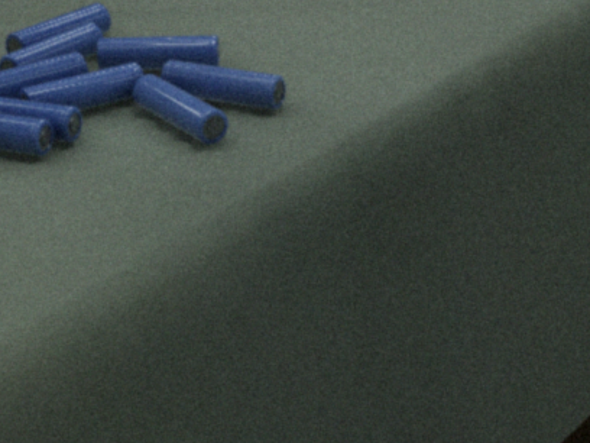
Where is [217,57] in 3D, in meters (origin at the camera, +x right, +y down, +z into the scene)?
(-0.042, -0.088, 1.031)

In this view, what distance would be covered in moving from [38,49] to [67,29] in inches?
1.70

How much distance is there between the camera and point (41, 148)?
93.4 cm

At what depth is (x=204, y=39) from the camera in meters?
1.032

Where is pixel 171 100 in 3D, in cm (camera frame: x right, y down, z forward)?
(-6.2, -6.0, 95.7)

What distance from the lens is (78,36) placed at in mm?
1047

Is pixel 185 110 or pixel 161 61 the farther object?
pixel 161 61

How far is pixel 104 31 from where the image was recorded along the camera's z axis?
109.1cm

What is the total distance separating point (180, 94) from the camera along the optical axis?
3.143 ft

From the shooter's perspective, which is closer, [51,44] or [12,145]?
[12,145]

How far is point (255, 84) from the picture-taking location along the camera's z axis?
0.976m

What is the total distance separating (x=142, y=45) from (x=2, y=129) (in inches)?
4.91

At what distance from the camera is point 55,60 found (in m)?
1.009

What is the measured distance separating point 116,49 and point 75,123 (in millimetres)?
92

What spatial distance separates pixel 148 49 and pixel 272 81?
91mm

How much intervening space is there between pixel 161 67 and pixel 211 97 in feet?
0.186

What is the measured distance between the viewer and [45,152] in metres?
0.937

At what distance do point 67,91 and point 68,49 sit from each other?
0.069 metres

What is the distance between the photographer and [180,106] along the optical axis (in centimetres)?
95.1

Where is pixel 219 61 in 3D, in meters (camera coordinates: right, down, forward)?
(-0.041, -0.087, 1.042)
